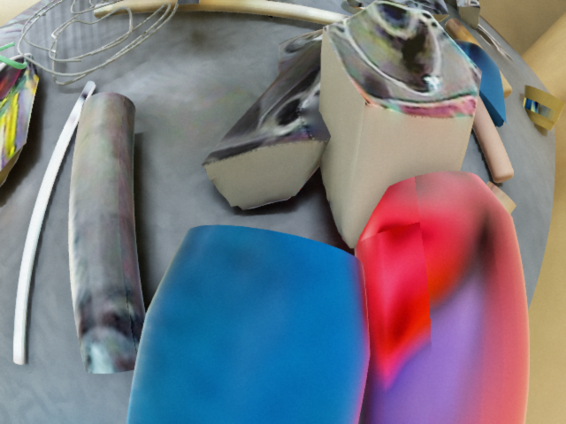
From this vantage point, how far off is the mottled grey cylinder at pixel [103, 146] (cm)? Digits only.
10.8
Looking at this photo, would you say the peach handle at pixel [494, 153] is nearer to the camera than the white rod at pixel [19, 331]? Reply YES or NO.
NO.
Tell me the distance between the camera and the surface at [433, 192]. [cm] Digits only.
9.3
The surface at [288, 268] — depth (cm)? Digits only.
6.7
Could you check if the surface at [302, 258] is closer to the camera than 16cm? Reply YES or NO.
YES.
What's the camera's distance to the surface at [457, 401] (cm)? Digits only.
6.2
